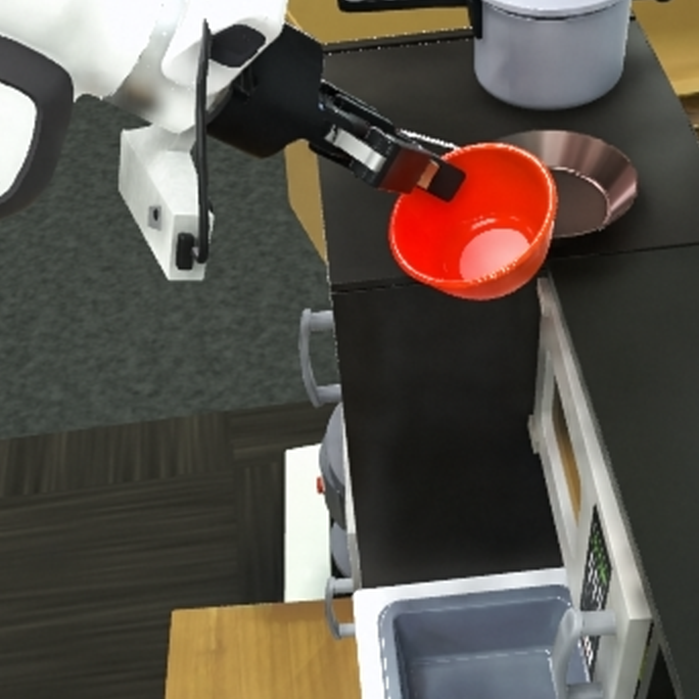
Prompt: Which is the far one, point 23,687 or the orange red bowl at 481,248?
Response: Point 23,687 is further away.

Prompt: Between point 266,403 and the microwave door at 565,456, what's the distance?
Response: That's roughly 65 in.

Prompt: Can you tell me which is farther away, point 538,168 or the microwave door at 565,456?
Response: The microwave door at 565,456 is further away.

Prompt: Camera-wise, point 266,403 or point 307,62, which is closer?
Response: Pretty sure it's point 307,62.

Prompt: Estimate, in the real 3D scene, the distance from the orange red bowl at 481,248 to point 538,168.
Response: Approximately 3 in.

